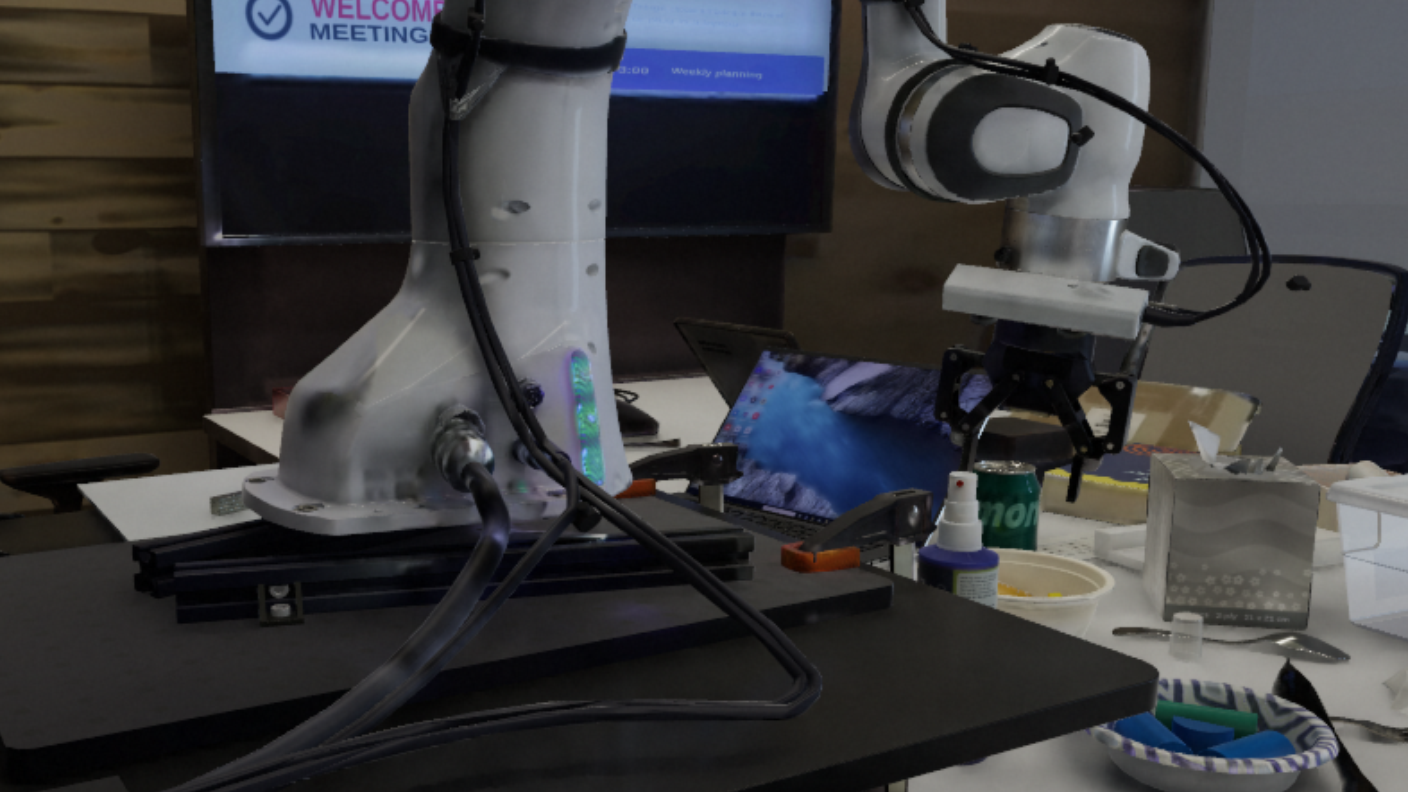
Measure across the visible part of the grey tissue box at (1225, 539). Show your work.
Real size: about 14.3 cm
Edge pixels: (1146, 535), (1314, 545)
Apparent size = sqrt((1314 - 1146)^2 + (545 - 535)^2) = 168 px
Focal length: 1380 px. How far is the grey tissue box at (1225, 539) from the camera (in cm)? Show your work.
Depth = focal length * real size / apparent size = 1380 * 14.3 / 168 = 117.5 cm
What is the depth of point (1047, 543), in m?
1.450
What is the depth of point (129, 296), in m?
2.564
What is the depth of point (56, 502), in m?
2.100
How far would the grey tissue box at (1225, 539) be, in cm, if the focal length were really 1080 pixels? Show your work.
Depth = focal length * real size / apparent size = 1080 * 14.3 / 168 = 91.9 cm
